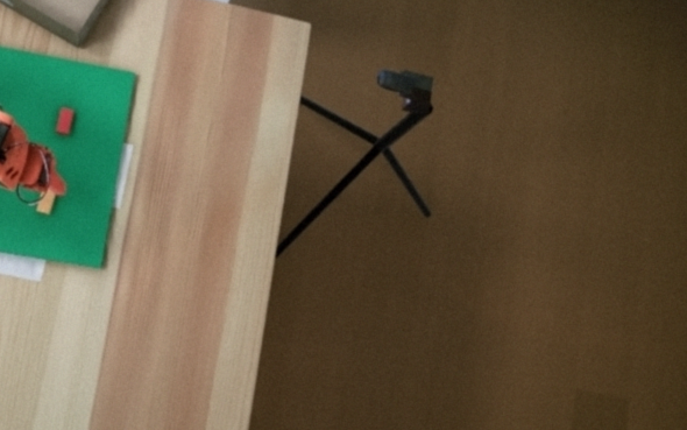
I need the actual distance from the spot at pixel <473, 67> to the spot at pixel <234, 352>, not the on-screen one. -> 1.16 m.
How much distance separates the camera from the spot at pixel <473, 67>? -> 2.28 m.
Give the depth of the spot at pixel <526, 105> relative to the camera. -> 2.29 m.
Depth-wise, which is further back, the spot at pixel <234, 352> or the spot at pixel <458, 6>? -> The spot at pixel <458, 6>.
